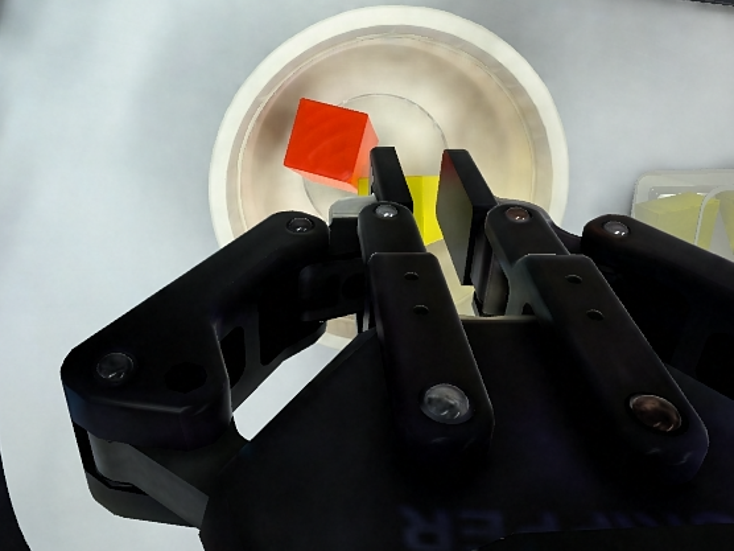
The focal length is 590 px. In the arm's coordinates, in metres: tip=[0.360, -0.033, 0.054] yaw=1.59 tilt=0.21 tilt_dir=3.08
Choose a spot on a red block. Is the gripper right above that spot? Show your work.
Red block: at (338, 143)
Going straight down, the gripper lands at: (366, 114)
Offset right in the image ≈ -0.017 m
Offset up in the image ≈ -0.003 m
Image right, in the arm's axes = (cos(yaw), sin(yaw)) = (cos(1.59), sin(1.59)) = (-0.019, 1.000)
Image up, in the arm's axes = (-sin(yaw), cos(yaw)) = (-1.000, -0.019)
Move = offset right × image right + offset up × image up = -0.017 × (-0.019, 1.000) + (-0.003) × (-1.000, -0.019) = (0.003, -0.017) m
Goal = tip + move = (0.360, -0.033) + (0.003, -0.017) = (0.363, -0.050) m
Distance to move = √(0.003² + (-0.017)²) = 0.017 m
Lined up (within 0.02 m)? 0.017 < 0.02, so yes
